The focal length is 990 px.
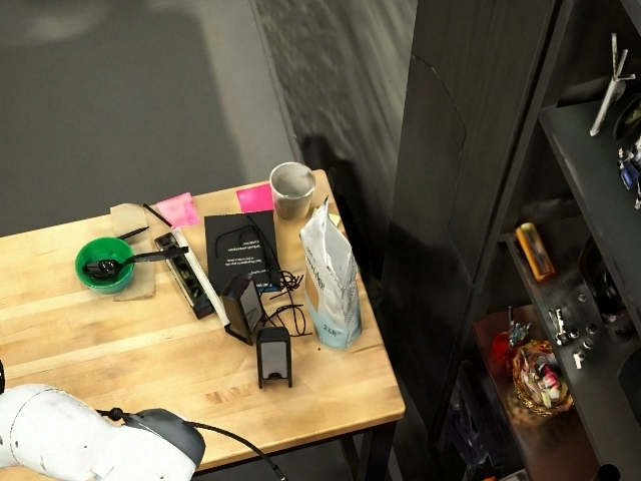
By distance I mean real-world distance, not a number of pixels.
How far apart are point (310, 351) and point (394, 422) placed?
0.218 metres

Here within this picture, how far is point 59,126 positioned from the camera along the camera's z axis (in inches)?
139.30

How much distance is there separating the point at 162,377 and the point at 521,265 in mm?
730

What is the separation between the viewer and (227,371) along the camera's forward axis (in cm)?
194.6

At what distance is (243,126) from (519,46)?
2014 mm

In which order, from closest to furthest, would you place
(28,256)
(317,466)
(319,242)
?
(319,242) < (28,256) < (317,466)

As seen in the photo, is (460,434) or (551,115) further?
(460,434)

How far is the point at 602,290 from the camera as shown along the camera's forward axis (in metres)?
1.800

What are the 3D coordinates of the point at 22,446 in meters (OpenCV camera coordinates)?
(-0.383, 0.265, 1.280)

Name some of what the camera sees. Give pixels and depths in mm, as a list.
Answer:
- black spoon (110, 270): 2042 mm
- box (251, 255): 2057 mm
- drinking cup (291, 198): 2026 mm
- black speaker (272, 341): 1796 mm

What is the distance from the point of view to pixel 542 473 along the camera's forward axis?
2074mm

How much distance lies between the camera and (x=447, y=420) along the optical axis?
249.9 centimetres

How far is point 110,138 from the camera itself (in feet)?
11.537

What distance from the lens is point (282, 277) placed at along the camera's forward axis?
2.019 m

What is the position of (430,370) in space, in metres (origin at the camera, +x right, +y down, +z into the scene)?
(0.296, 0.351, 2.689)

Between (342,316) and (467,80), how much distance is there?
0.503 meters

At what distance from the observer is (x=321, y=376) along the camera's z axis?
1.944 meters

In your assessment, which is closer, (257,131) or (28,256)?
(28,256)
